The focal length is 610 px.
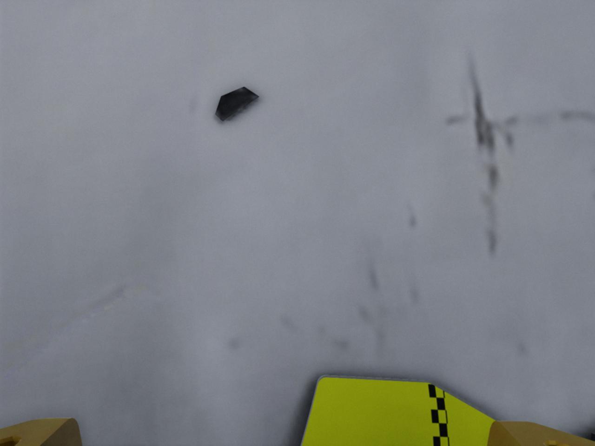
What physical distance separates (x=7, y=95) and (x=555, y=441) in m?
0.127

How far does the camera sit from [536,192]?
0.134m

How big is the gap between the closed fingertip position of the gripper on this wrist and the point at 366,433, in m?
0.030

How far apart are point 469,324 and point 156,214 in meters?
0.071

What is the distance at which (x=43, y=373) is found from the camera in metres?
0.127

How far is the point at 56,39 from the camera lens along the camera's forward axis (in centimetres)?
13.7

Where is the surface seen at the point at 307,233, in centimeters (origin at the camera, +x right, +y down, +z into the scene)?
(0.2, 0.2, 13.2)

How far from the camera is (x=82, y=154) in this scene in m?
0.134

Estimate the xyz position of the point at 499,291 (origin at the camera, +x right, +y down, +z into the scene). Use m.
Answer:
(0.043, 0.015, 0.131)

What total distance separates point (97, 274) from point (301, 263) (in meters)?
0.044

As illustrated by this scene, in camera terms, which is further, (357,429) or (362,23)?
(362,23)

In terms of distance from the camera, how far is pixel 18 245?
0.131 m

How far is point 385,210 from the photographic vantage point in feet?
0.436

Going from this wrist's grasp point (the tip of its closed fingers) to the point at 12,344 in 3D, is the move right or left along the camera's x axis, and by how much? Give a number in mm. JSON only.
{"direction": "left", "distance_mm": 57}

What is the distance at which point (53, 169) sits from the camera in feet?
0.437

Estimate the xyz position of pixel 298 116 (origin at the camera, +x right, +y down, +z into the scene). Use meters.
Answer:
(0.000, -0.024, 0.136)

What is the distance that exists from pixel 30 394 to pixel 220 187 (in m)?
0.058

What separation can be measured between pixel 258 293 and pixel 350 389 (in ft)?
0.090

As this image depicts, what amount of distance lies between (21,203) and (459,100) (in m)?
0.099

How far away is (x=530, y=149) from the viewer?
0.135 meters

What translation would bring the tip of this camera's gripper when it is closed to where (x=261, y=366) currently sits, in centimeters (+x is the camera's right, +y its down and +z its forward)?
(-0.5, -0.4, 3.4)

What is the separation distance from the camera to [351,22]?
0.139 meters
